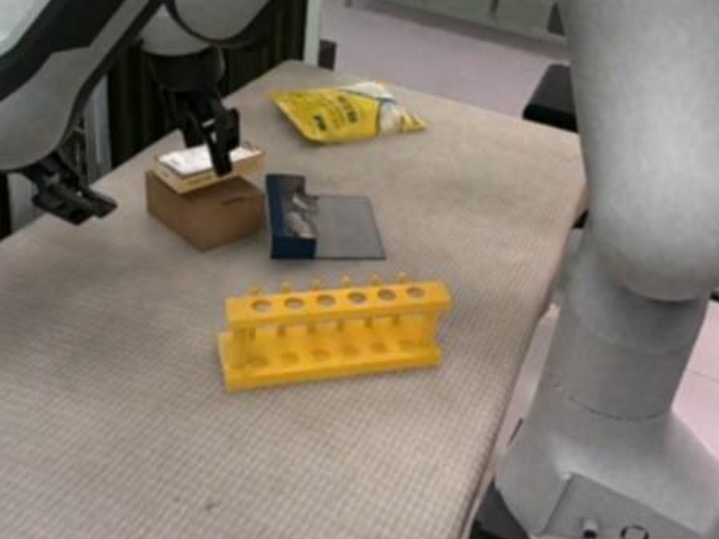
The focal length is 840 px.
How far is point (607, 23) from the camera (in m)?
0.524
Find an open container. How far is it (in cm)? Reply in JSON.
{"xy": [337, 219], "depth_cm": 109.9}
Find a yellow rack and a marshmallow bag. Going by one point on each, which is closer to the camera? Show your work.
Yellow rack: pixel (267, 346), depth ≈ 84.4 cm
Marshmallow bag: pixel (336, 120), depth ≈ 129.9 cm
Comparison: 84.4 < 129.9
Closer: yellow rack
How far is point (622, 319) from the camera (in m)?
0.624
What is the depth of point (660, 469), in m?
0.676
